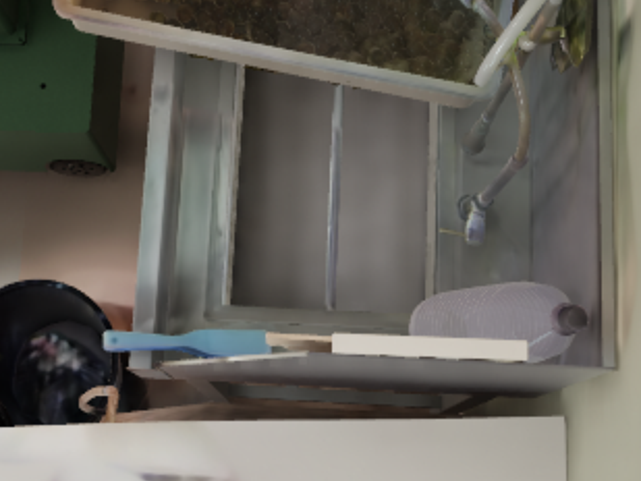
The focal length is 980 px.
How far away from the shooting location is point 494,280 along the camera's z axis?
1.400m

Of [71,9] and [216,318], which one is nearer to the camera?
[71,9]

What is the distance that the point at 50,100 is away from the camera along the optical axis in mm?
1902

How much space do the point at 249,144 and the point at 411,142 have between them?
0.858 feet

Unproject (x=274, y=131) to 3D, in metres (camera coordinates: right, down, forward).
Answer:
(-0.075, -0.178, 1.608)

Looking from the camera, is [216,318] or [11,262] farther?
[11,262]

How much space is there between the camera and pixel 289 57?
1305mm

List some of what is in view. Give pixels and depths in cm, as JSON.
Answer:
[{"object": "white rectangular strip", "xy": [453, 345], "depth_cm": 102.8}]

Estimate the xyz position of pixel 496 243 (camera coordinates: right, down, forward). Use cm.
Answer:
(24.7, 0.5, 141.2)

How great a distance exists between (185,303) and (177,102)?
29.5 centimetres

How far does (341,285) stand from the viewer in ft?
5.082

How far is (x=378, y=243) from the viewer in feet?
5.136

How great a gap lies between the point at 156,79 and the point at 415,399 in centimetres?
83.7

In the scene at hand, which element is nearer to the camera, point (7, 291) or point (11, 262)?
point (7, 291)

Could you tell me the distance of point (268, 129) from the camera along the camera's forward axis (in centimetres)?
160.9

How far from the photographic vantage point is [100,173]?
7.057ft

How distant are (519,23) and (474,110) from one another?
552 millimetres

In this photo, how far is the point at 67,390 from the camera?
1.975m
